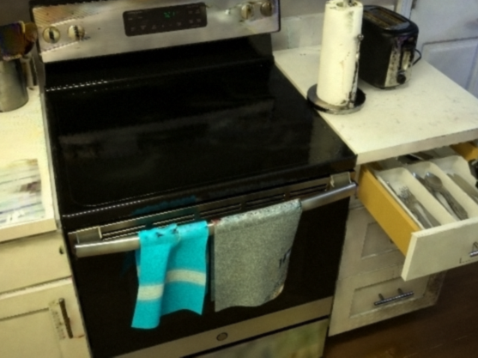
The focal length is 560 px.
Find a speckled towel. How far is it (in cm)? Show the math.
Location: (254, 279)
Edge pixels: (211, 254), (290, 254)
Size in pixels = 290 - 211 = 79 px
Physical size ≈ 21.8 cm
Depth = focal length * physical size / size in pixels = 560 * 21.8 / 79 = 154.5 cm
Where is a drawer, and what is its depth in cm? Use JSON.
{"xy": [426, 252], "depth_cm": 133.2}
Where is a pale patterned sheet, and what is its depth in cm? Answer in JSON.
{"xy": [2, 187], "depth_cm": 132.1}
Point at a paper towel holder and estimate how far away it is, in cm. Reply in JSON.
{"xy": [360, 95], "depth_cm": 165.8}
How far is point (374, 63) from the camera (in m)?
1.674
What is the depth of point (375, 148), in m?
1.468
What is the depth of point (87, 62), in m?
1.684
